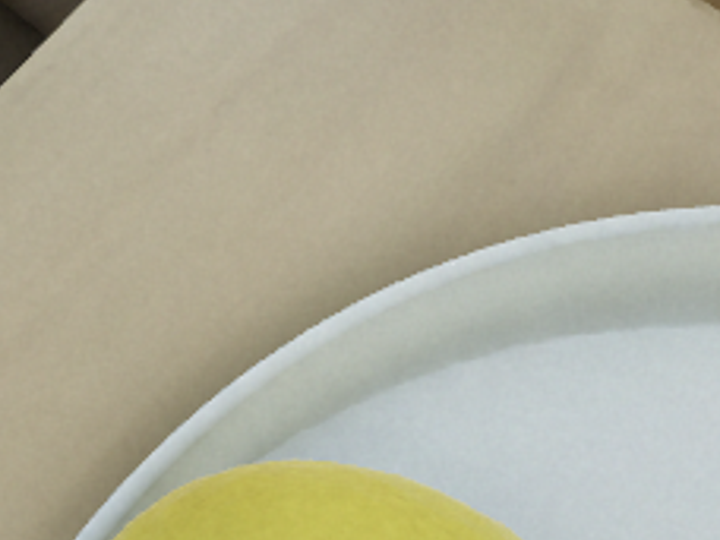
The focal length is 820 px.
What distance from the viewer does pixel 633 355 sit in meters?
0.150

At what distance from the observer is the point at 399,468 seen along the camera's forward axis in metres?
0.136

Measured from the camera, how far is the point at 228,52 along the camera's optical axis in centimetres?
16.3

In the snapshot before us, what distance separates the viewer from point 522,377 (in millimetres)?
145

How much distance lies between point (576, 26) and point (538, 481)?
0.090 meters

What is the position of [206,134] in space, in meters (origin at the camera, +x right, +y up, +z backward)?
(-0.030, 0.025, -0.157)

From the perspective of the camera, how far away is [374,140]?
0.163m

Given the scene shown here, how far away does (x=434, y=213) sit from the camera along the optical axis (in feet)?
0.526

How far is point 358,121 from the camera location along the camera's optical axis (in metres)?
0.164

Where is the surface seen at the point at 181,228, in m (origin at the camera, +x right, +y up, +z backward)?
(-0.033, 0.007, -0.150)

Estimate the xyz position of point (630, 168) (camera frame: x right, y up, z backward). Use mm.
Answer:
(47, 17, -171)

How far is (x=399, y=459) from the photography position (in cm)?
13.7

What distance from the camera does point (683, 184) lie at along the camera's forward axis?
0.563 ft
